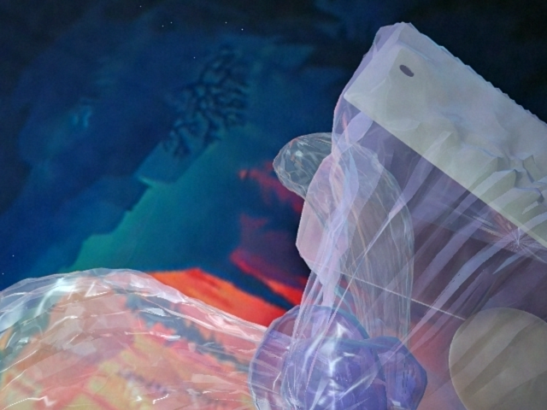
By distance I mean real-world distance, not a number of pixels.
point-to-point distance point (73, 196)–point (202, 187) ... 8.0 cm
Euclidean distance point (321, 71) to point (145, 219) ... 14.2 cm
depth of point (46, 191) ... 22.7 cm
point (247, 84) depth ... 23.1 cm
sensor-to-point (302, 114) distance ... 22.7 cm
